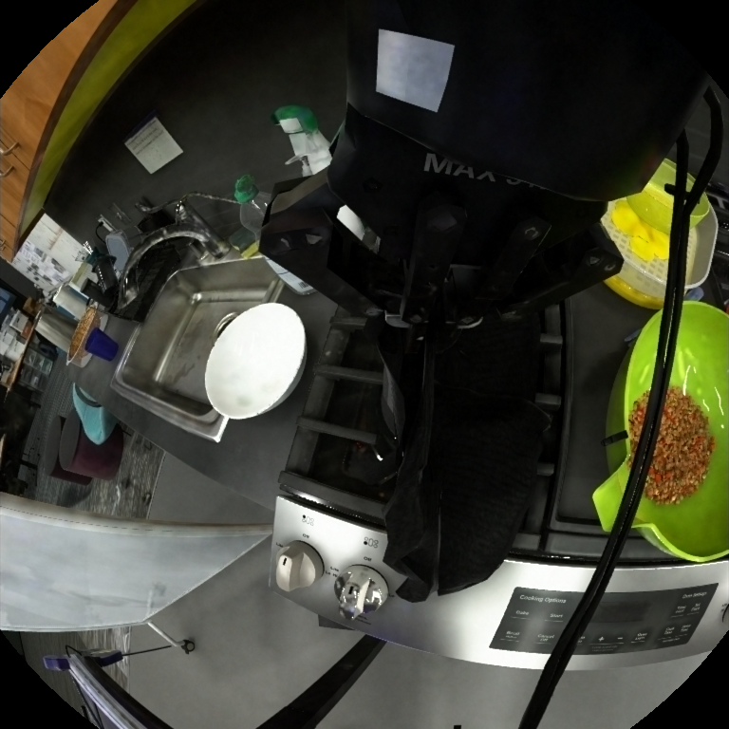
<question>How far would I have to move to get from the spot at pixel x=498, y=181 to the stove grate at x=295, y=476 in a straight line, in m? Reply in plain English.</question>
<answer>I'd say 0.286 meters.</answer>
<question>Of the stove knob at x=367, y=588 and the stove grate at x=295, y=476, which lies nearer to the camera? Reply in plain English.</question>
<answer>The stove knob is nearer.</answer>
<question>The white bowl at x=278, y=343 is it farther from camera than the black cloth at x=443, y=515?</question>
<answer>yes</answer>
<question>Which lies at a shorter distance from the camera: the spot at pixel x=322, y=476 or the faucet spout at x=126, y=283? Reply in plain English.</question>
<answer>That's the spot at pixel x=322, y=476.</answer>
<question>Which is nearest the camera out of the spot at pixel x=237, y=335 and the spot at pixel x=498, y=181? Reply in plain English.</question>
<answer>It's the spot at pixel x=498, y=181.</answer>
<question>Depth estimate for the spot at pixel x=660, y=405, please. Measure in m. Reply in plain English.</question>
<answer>Maybe 0.096 meters.</answer>
